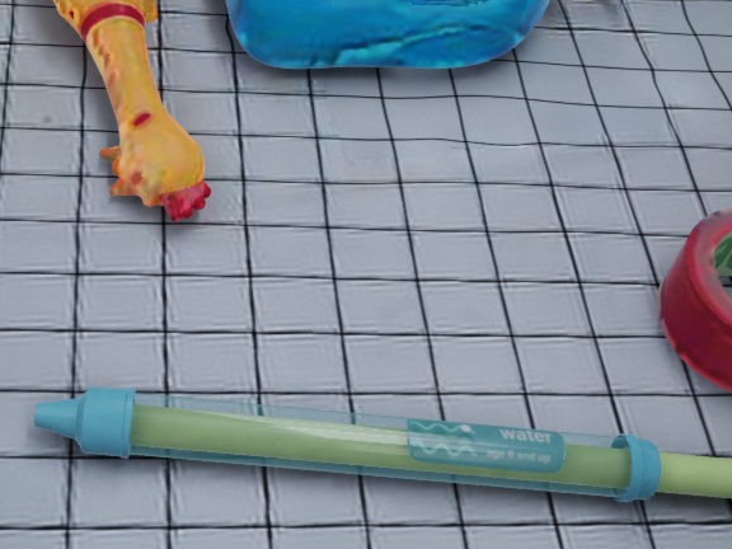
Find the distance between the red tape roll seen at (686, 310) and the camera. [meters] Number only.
0.700
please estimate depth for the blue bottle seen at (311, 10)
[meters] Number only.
0.763
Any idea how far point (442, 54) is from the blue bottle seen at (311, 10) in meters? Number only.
0.098
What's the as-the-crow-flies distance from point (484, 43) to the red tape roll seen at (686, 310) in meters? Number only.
0.230
